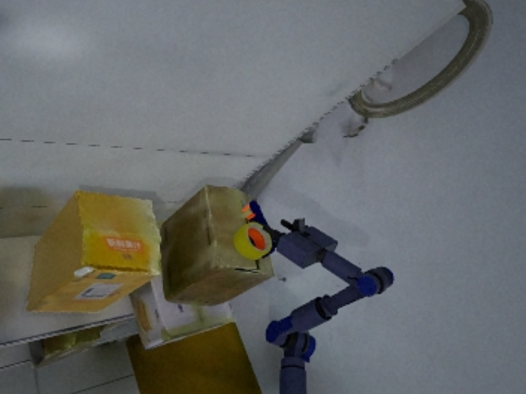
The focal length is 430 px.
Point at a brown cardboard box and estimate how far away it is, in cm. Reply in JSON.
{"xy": [202, 227], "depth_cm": 121.1}
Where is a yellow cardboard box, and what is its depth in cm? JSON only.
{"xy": [102, 260], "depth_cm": 100.1}
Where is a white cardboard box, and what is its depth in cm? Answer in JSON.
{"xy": [190, 321], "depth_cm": 131.5}
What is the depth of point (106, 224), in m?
1.04
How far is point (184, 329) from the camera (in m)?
1.29
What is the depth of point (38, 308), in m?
1.16
